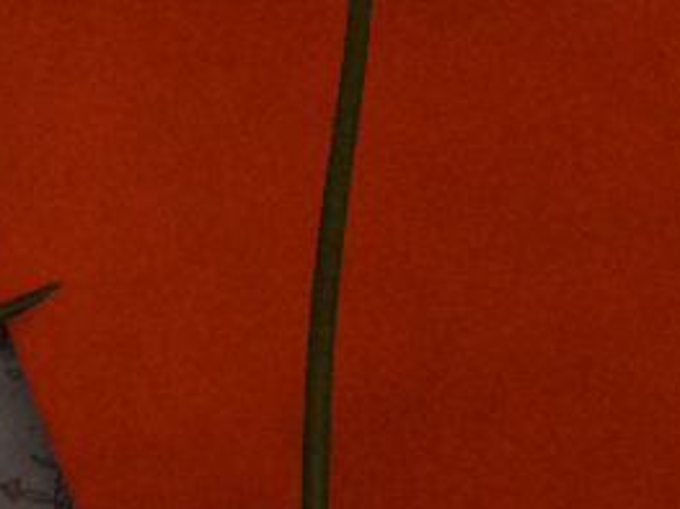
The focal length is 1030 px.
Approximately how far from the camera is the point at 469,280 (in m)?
0.263

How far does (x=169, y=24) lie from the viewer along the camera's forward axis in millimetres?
312

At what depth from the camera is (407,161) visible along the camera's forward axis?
0.939 feet

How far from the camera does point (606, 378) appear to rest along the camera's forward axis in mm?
249

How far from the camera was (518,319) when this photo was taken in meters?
0.257

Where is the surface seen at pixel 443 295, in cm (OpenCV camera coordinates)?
(2.6, 1.0, 26.1)

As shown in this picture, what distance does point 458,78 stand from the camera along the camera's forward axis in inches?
11.89

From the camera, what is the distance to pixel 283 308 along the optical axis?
0.258 m

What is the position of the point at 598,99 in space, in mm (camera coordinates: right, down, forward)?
(75, -45, 298)

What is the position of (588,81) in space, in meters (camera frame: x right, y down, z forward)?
(0.073, -0.051, 0.302)

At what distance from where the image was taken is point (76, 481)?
239 mm

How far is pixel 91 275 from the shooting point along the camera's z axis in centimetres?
26.6
